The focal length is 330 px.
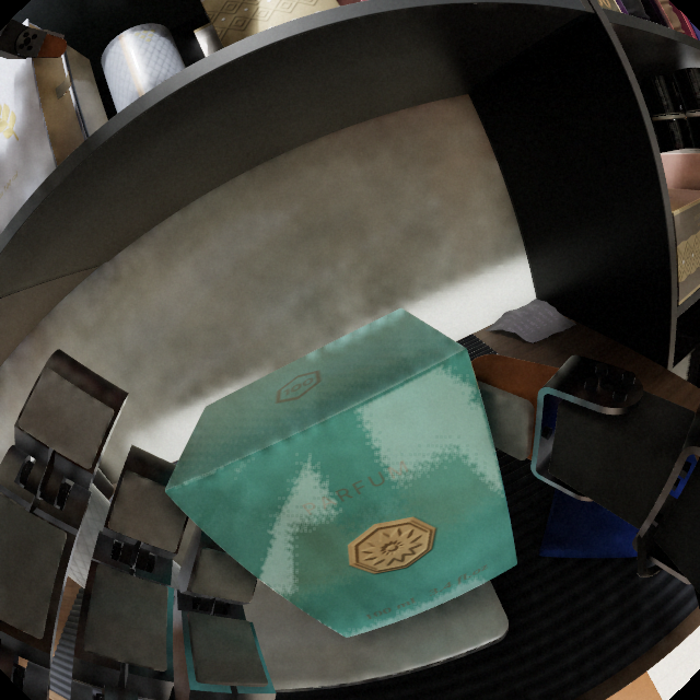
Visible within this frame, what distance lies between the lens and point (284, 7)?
0.14m

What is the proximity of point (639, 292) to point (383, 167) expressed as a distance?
33.4cm

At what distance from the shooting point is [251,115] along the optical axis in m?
0.20

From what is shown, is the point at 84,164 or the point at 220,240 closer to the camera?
the point at 84,164

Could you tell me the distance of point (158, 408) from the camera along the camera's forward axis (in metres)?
0.46

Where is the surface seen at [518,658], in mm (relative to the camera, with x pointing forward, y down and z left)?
(108, 176, -96)

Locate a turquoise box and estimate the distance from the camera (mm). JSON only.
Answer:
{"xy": [388, 482], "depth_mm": 91}

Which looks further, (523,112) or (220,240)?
(220,240)

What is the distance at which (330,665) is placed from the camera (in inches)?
5.22

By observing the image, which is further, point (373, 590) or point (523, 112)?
point (523, 112)

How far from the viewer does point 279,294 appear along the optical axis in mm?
419

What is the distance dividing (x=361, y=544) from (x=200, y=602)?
78 millimetres

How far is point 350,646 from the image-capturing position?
5.60 inches

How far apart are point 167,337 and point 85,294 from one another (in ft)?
0.53

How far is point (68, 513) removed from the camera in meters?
0.06

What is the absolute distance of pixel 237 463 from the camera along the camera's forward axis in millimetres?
82

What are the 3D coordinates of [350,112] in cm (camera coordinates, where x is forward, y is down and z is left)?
(28.8, -25.7, -0.1)

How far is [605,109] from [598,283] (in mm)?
198
